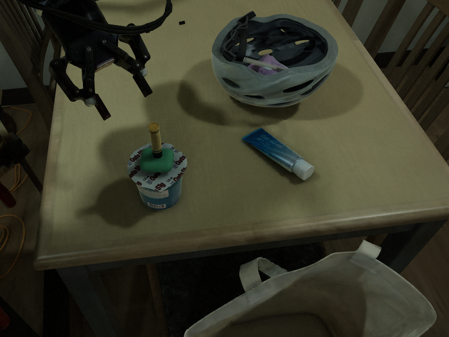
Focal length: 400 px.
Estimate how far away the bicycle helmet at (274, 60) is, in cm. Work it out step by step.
Physical size ~ 23.7 cm
Edges: (211, 54), (334, 66)
Size in pixels = sqrt((334 - 211)**2 + (66 - 54)**2) = 124 px
Distance from the camera = focal length * physical size / size in pixels = 400 * 23.7 / 124 = 76.5 cm
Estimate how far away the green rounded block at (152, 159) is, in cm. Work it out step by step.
Physical size ~ 5.2 cm
Edges: (140, 159), (173, 160)
Size in pixels = sqrt((173 - 140)**2 + (160 - 159)**2) = 33 px
Distance from the camera = focal length * physical size / size in pixels = 400 * 5.2 / 33 = 63.0 cm
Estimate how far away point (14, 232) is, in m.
1.562
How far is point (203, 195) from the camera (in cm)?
71.9
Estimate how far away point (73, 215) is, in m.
0.697
